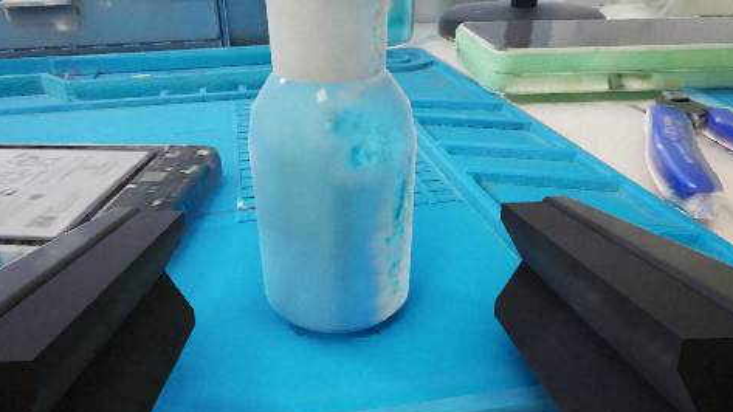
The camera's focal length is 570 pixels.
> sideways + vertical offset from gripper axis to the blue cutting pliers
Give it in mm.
The horizontal and vertical correction to target the blue cutting pliers is 102 mm right and 5 mm up.
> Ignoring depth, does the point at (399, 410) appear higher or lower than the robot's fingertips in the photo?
In the photo, the point at (399, 410) appears lower than the robot's fingertips.
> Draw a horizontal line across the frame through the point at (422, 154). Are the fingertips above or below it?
In the frame, the fingertips are below the point at (422, 154).
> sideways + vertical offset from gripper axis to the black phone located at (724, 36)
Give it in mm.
The horizontal and vertical correction to target the black phone located at (724, 36) is 187 mm right and 49 mm up.
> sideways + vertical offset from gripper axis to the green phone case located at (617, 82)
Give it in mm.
The horizontal and vertical correction to target the green phone case located at (617, 82) is 129 mm right and 28 mm up.
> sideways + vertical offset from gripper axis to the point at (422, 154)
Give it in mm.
The horizontal and vertical correction to target the point at (422, 154) is 31 mm right and 5 mm up.
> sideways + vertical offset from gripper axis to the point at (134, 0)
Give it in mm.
The horizontal and vertical correction to target the point at (134, 0) is 112 mm left and 71 mm up.
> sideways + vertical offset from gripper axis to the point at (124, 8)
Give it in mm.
The horizontal and vertical correction to target the point at (124, 8) is 117 mm left and 67 mm up.
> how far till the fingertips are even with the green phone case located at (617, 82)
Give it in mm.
Only counting the approach direction, the green phone case located at (617, 82) is forward of the fingertip plane by 164 mm.
